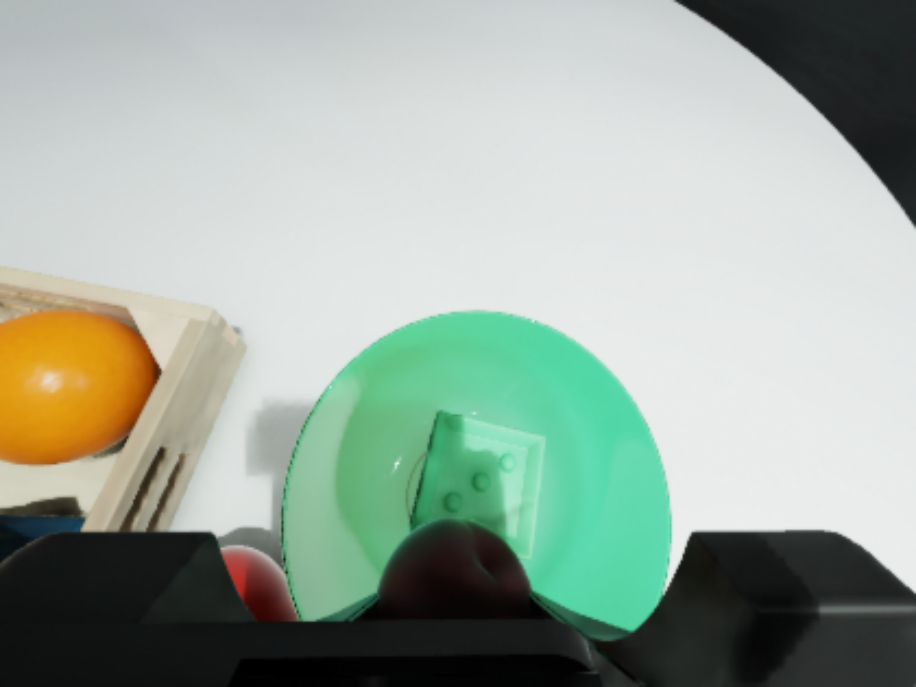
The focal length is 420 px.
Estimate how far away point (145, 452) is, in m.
0.18
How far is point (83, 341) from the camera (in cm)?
18.1
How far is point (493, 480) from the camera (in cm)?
19.5
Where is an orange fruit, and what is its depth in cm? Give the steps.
Location: (88, 387)
Edges: (52, 310), (52, 463)
Size in the image = 463 - 310 = 153 px
Actual size ≈ 6.5 cm
Distance = focal length · actual size / size in the image = 420 · 6.5 / 153 = 17.8 cm
